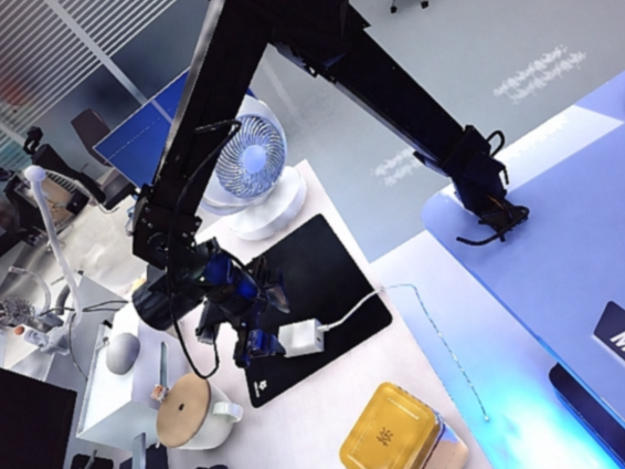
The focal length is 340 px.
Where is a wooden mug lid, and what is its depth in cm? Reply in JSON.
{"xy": [192, 393], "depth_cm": 50.5}
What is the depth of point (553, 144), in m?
0.524
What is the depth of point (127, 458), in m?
0.604
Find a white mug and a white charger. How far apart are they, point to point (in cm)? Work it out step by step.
White mug: at (218, 419), depth ≈ 49.3 cm
White charger: at (304, 334), depth ≈ 51.6 cm
Difference in the image plane ≈ 17.3 cm
Depth difference = 51.6 - 49.3 = 2.3 cm
Distance = √(difference in the image plane² + depth difference²) = √(17.3² + 2.3²) = 17.5 cm
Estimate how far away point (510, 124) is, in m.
1.584
